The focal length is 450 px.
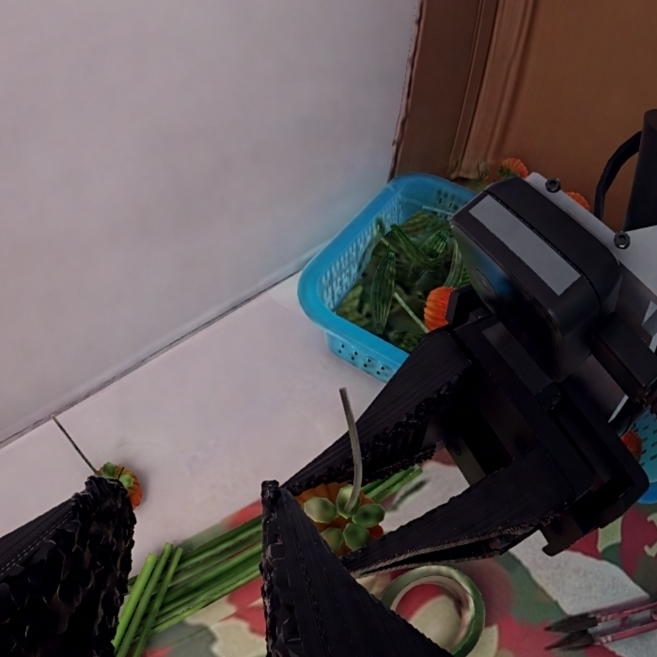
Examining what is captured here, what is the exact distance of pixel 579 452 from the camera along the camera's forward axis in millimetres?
126

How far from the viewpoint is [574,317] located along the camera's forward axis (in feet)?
0.269

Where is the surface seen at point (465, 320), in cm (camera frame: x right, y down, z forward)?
(5.6, -0.2, 17.8)

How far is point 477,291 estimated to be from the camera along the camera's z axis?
12.9 centimetres

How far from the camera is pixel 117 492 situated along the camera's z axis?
6.9 centimetres

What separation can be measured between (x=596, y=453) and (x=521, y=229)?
0.266 ft

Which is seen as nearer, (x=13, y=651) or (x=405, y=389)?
(x=13, y=651)

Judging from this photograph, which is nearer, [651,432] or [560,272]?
[560,272]

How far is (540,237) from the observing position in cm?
8.9

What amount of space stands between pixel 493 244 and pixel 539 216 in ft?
0.041

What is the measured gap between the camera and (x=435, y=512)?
0.402ft

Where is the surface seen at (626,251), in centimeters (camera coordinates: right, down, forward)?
(7.0, -1.6, 8.8)

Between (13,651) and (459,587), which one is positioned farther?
(459,587)

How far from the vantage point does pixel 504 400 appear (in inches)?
5.31

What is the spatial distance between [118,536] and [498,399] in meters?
0.115

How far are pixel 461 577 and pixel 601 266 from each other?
20.8 centimetres

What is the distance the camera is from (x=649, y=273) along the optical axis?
0.275 feet
